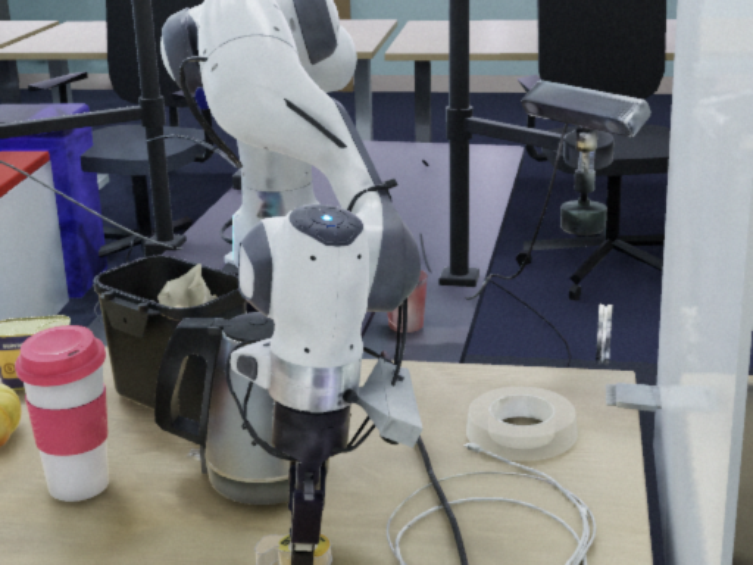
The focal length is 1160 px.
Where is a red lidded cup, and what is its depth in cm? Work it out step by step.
Pixel: (53, 352)
Edges: (15, 366), (104, 344)
Apparent size = sqrt((104 - 15)^2 + (366 - 344)^2) = 92 px
True size: about 9.6 cm
Distance from the camera = focal length * true size / apparent size = 1160 * 9.6 / 92 = 121.0 cm
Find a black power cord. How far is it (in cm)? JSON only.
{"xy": [456, 527], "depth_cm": 120.0}
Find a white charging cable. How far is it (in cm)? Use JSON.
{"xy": [474, 446], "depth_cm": 136.7}
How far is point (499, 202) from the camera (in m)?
2.381
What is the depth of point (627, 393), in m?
1.477
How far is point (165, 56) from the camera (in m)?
1.389
